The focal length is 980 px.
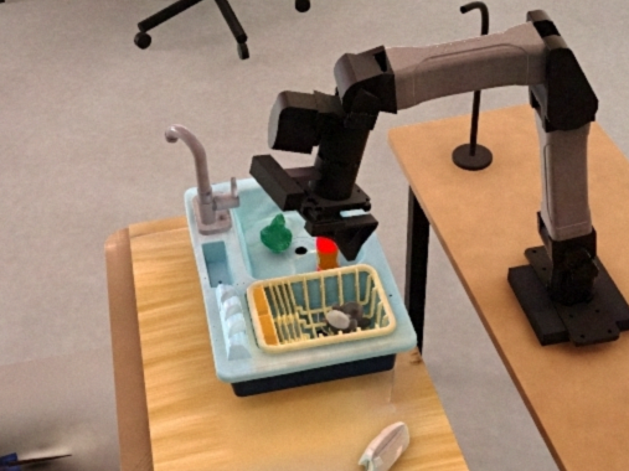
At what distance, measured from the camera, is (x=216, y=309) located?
4.415 ft

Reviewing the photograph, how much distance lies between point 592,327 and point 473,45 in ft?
1.59

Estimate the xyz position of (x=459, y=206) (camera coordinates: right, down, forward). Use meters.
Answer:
(0.245, -0.049, 1.660)

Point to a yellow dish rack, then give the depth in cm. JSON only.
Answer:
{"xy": [266, 317], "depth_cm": 132.6}

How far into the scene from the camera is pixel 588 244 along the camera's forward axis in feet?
4.46

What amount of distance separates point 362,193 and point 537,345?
14.49 inches

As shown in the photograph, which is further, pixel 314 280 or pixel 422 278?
pixel 422 278

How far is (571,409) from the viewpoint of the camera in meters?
1.34

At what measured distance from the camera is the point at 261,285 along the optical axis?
4.490ft

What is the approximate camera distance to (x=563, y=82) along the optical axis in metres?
1.15

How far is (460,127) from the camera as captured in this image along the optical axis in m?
1.83

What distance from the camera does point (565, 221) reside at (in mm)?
1329

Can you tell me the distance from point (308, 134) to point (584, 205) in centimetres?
40.4

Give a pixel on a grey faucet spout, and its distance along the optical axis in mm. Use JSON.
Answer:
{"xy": [218, 202], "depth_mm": 1440}

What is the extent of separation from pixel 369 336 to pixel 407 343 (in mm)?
51

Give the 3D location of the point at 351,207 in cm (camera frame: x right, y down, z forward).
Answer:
(4.7, -3.5, 124.2)

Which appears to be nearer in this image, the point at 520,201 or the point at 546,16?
the point at 546,16

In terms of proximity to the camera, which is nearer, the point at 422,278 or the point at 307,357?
the point at 307,357

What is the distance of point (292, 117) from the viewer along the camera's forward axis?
3.819ft
